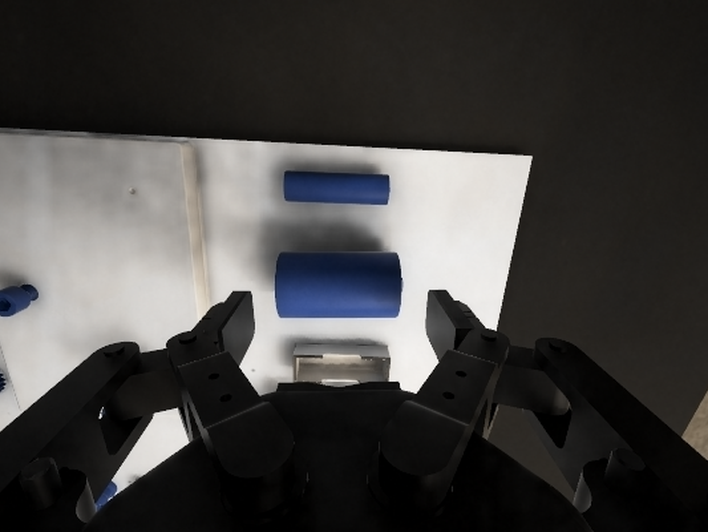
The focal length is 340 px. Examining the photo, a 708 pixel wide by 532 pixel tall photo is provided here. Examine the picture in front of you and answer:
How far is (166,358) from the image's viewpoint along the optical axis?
0.103 m

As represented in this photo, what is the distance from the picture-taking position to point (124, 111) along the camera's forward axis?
164 millimetres

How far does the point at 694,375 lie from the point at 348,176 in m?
0.260

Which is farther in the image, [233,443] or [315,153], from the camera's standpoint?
[315,153]

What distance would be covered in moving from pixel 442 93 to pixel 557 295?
5.22 inches

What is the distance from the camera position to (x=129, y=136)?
0.162 metres

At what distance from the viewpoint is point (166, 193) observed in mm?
158

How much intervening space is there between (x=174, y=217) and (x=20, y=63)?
99mm

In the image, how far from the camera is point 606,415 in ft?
0.247

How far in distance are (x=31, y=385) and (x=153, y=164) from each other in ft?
0.479

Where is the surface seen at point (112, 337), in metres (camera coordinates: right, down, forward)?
(-0.128, 0.037, 0.180)

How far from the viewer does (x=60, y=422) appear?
2.82 inches

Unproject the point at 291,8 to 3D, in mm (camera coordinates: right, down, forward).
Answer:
(-28, -116, 154)

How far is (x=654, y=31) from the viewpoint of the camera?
0.535 ft

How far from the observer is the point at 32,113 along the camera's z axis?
6.42 inches

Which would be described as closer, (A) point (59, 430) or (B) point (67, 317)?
(A) point (59, 430)

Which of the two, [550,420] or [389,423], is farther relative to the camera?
[550,420]

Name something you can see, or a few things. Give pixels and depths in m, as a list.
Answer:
- slim blue bar (330, 184): 0.159 m
- large blue cylinder (338, 289): 0.156 m
- blue bolt (9, 306): 0.162 m
